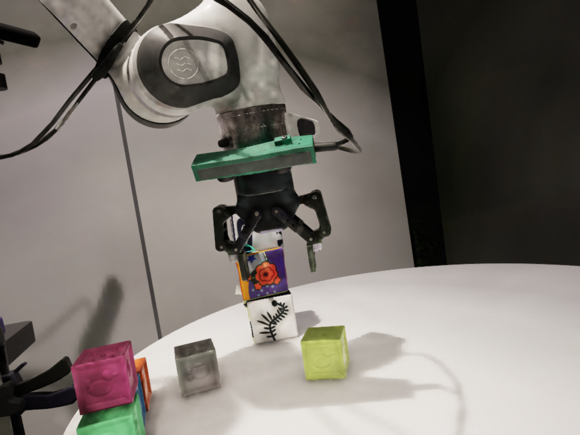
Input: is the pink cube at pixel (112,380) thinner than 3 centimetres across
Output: no
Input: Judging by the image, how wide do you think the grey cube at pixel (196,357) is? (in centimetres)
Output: around 5.4 centimetres
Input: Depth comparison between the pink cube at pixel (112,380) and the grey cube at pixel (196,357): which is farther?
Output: the grey cube
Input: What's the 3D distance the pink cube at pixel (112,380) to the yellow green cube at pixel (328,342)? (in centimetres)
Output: around 26.0 centimetres
